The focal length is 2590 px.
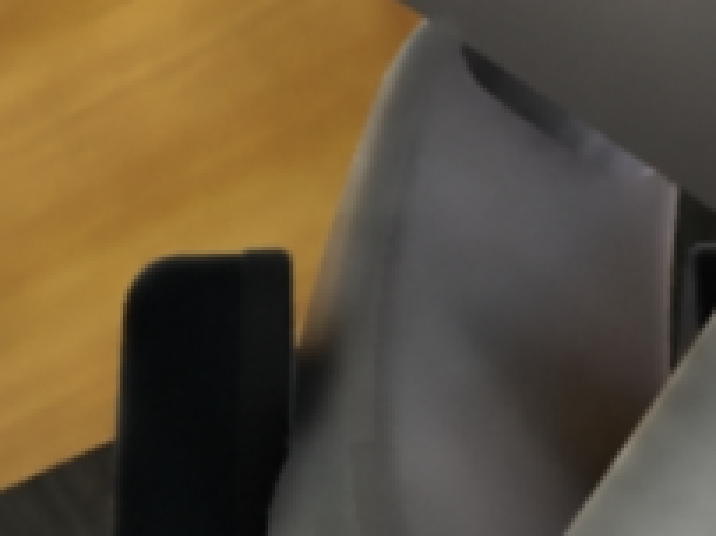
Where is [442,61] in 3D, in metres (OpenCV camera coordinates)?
(0.004, -0.011, 0.134)

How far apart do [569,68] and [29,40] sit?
0.92 meters

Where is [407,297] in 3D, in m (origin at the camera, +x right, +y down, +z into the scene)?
(0.002, 0.001, 0.106)

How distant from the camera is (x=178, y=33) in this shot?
923 millimetres

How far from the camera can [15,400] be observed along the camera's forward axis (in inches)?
37.94

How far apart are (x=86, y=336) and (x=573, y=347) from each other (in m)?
0.85

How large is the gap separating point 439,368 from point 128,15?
2.728ft

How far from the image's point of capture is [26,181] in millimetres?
940

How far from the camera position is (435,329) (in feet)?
0.34

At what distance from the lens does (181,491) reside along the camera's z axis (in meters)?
0.09

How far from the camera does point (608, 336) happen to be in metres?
0.12

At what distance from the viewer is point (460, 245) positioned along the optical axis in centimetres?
11.6

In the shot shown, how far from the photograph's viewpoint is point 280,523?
0.09 m

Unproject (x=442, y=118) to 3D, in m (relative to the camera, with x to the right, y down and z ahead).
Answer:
(0.004, -0.007, 0.128)

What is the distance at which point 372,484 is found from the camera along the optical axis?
0.08m
